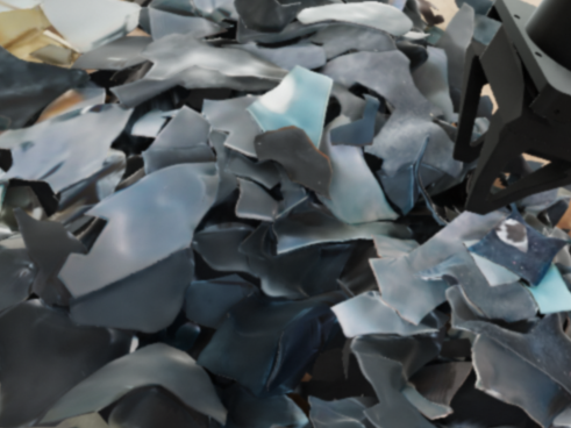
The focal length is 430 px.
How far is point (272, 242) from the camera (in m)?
0.358
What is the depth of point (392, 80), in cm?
41.0
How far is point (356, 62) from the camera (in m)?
0.419
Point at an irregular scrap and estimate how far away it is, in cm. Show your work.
Pixel: (277, 142)
Opposite edges: (261, 133), (332, 176)
Size in pixels = √((332 - 261)² + (176 - 133)²) = 83 px
True size ≈ 6.8 cm
Distance from the camera = focal length · true size / size in pixels = 430 · 6.8 / 83 = 35.2 cm
